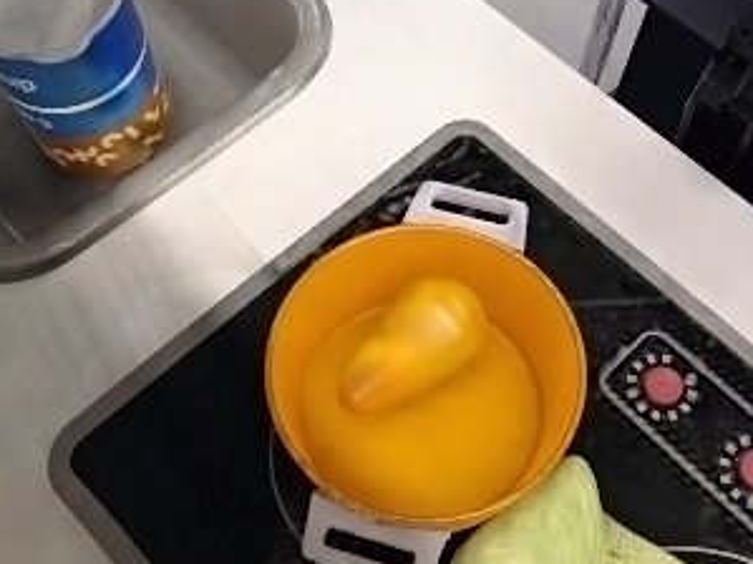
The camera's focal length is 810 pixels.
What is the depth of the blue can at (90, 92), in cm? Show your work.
True size ≈ 6.1 cm
Endpoints: (23, 119), (158, 66)
Size in the image = sqrt((158 - 23)^2 + (119 - 66)^2) = 145 px
Depth = focal length * true size / size in the image = 810 * 6.1 / 145 = 34.1 cm
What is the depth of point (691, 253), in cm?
27.6
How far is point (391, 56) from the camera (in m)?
0.314
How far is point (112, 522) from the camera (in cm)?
24.6
